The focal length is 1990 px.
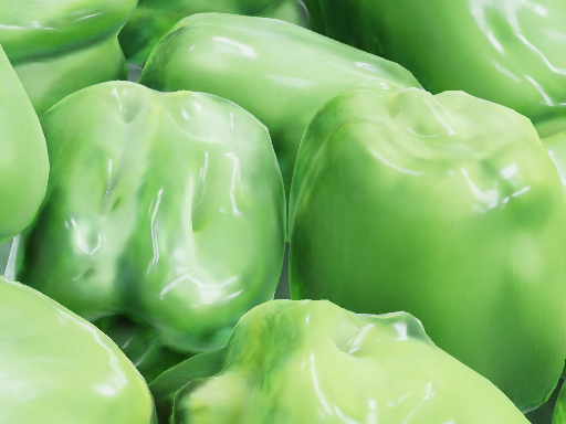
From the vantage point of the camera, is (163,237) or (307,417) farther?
(163,237)

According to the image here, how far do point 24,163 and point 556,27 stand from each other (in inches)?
7.78

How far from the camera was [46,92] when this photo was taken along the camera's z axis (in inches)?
23.39

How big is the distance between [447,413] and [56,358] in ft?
0.301

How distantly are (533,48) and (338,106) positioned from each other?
0.099 meters

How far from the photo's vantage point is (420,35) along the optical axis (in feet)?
2.006

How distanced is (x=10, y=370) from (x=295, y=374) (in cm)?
6.7

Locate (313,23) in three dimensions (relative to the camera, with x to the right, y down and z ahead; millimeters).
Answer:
(10, -60, 636)

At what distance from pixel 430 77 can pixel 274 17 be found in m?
0.058

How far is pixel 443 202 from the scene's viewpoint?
0.511 meters

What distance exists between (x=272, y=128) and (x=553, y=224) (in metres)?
0.091

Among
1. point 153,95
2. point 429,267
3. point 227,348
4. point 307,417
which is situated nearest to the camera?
point 307,417

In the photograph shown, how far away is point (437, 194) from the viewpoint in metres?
0.511

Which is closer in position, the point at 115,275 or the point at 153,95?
the point at 115,275

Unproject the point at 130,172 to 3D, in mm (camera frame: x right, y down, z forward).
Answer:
(-40, -10, 517)

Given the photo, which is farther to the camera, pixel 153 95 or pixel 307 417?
pixel 153 95

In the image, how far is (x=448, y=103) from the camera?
544 mm

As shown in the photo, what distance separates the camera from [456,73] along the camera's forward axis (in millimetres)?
605

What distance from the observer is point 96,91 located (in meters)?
0.551

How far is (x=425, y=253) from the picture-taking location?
0.515 metres

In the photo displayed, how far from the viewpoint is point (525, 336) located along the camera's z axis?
53.0cm

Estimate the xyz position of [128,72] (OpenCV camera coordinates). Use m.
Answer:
(-0.050, -0.046, 0.646)

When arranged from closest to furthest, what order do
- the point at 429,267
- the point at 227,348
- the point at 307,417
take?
the point at 307,417 → the point at 227,348 → the point at 429,267
